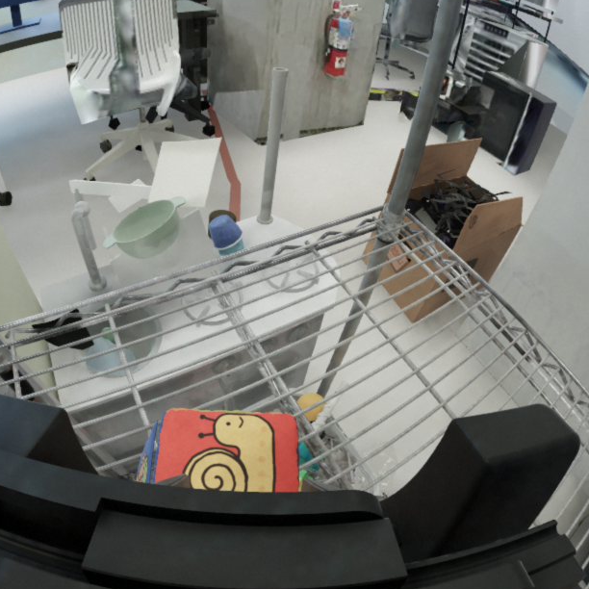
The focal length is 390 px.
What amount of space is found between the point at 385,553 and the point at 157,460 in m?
0.191

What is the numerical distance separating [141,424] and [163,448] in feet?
1.910

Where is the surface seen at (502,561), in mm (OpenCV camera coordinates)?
(24, 32, 33)

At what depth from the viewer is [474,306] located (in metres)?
0.399

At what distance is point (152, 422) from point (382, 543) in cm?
77.4

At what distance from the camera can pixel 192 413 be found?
0.209 metres

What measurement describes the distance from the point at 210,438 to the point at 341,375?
0.984 metres

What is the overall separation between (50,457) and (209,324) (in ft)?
2.079

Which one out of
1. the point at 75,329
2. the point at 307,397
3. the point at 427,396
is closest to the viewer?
the point at 75,329

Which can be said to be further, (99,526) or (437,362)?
(437,362)

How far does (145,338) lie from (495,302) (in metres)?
0.378

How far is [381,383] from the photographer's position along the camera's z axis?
3.769 feet

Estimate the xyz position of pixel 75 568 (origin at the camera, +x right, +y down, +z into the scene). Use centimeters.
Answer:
(-2.1, 3.0, 2.9)

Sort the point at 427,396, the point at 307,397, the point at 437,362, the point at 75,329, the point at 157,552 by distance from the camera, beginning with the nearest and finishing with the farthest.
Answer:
the point at 157,552, the point at 75,329, the point at 307,397, the point at 427,396, the point at 437,362

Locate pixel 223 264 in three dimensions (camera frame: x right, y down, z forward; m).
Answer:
(-0.141, -0.060, 0.762)

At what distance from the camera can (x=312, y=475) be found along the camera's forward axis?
705mm

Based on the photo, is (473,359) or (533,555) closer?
(533,555)

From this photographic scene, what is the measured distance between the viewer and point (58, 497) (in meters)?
0.030

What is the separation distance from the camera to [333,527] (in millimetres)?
34

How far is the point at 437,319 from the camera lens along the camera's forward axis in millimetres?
1335

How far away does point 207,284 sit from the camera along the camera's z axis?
40.6 centimetres

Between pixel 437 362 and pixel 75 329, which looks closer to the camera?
pixel 75 329

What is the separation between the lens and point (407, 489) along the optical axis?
0.062 metres
